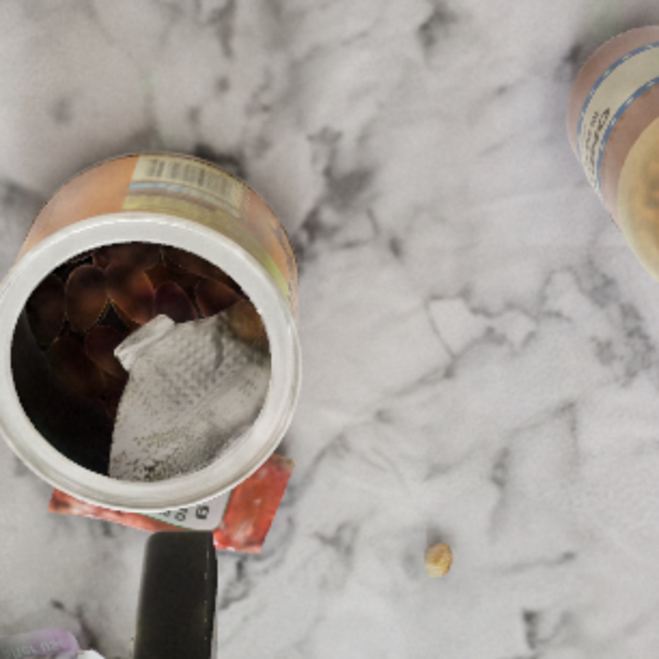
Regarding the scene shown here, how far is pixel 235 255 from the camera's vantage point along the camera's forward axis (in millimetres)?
379

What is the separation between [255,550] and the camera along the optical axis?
0.472 metres

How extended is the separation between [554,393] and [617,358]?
22 millimetres

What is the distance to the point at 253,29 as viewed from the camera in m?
0.419

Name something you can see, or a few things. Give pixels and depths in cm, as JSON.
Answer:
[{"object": "orange-brown container", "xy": [136, 259], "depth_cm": 42.3}]

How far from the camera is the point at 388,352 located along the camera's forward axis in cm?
45.6

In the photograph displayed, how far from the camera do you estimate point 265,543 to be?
0.481 metres

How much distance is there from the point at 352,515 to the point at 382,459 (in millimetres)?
22

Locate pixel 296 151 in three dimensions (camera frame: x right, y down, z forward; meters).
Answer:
(-0.010, -0.051, 0.432)

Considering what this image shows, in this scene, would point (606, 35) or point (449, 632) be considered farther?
point (449, 632)

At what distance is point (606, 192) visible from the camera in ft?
1.206

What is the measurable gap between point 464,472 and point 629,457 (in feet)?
0.170

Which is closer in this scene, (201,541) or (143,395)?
(201,541)

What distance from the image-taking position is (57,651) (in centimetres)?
49.5

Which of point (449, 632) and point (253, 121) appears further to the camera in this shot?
point (449, 632)

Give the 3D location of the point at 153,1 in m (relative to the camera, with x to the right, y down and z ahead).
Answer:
(-0.049, -0.092, 0.415)

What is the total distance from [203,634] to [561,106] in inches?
12.55

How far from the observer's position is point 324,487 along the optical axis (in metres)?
0.474
